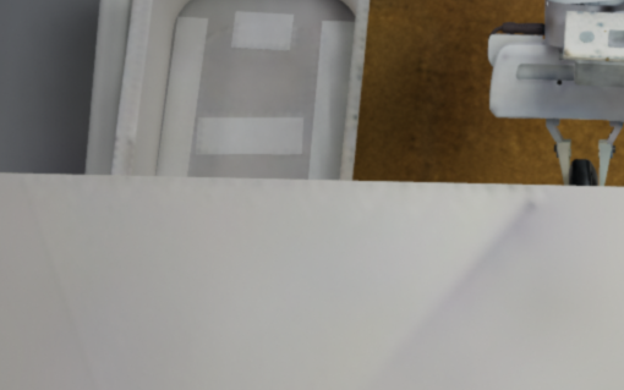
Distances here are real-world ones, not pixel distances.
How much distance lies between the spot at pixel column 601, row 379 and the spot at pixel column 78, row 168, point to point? 1.2m
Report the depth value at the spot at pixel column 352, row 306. 2.9m
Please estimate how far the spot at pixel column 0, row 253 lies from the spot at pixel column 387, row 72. 0.8m
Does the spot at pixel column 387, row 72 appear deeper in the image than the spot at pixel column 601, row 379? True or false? true
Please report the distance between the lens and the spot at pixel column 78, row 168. 3.8m
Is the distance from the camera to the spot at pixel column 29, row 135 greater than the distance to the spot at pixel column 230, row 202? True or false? true
